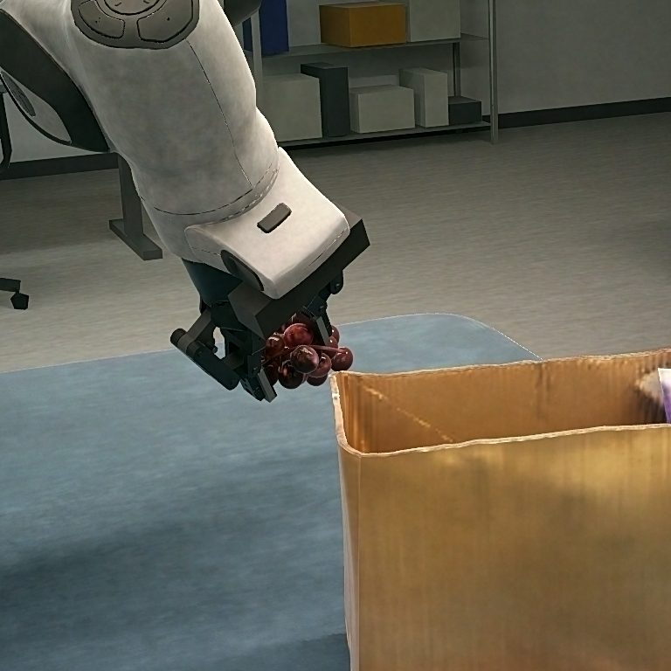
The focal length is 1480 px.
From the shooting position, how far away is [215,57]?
792 millimetres

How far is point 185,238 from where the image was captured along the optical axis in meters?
0.879

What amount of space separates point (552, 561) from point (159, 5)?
0.350 m

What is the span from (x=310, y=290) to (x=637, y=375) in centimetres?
19.8

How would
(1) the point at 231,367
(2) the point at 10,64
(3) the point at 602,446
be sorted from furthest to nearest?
(1) the point at 231,367, (2) the point at 10,64, (3) the point at 602,446

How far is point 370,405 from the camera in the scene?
0.849 m

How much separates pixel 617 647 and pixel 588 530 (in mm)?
66

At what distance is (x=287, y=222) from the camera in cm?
86.3

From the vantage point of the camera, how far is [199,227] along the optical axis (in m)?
0.863

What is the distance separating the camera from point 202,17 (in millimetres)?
781

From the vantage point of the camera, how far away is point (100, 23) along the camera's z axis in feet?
2.541

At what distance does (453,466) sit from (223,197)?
23.0 centimetres

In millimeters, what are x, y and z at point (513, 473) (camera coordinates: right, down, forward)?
(86, 67, 721)

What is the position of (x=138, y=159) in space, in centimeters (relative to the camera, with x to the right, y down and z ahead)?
(-11.0, -9.8, 83.0)

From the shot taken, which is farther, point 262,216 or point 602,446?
point 262,216

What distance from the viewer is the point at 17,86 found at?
863 millimetres

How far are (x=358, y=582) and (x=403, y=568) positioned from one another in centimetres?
2.3

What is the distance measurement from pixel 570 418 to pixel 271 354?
0.853 ft

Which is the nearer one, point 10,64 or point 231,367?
point 10,64

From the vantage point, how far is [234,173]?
84.8 cm

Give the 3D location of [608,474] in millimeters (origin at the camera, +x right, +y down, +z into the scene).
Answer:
(133, 68, 724)

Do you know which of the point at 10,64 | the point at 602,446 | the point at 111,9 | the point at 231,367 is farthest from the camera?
the point at 231,367

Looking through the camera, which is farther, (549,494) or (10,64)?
(10,64)
